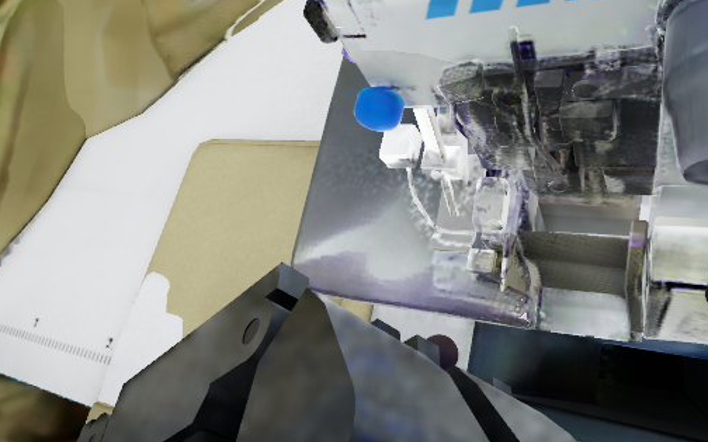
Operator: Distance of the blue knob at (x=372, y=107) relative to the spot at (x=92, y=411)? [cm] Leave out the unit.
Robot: 34.7
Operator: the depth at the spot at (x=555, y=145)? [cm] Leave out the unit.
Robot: 18.2
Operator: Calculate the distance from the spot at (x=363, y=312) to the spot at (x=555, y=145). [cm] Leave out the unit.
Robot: 18.1
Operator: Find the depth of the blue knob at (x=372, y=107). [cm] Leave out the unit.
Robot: 16.7
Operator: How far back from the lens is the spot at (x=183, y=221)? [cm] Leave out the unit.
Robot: 41.9
